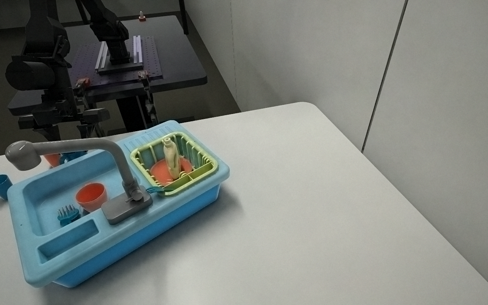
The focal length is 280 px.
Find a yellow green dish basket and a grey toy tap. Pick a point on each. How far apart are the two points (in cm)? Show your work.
Yellow green dish basket: at (186, 182), depth ≈ 59.0 cm
Grey toy tap: at (114, 214), depth ≈ 49.2 cm
Gap across the image ≈ 11.7 cm
Depth gap = 59.0 - 49.2 = 9.8 cm
Total distance = sqrt(gap across the image^2 + depth gap^2) = sqrt(11.7^2 + 9.8^2) = 15.3 cm
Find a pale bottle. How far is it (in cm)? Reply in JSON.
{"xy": [173, 154], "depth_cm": 61.0}
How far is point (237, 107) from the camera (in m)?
2.264
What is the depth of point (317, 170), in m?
0.727
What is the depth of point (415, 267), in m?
0.519
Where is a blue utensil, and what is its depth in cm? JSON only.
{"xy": [66, 215], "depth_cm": 56.5}
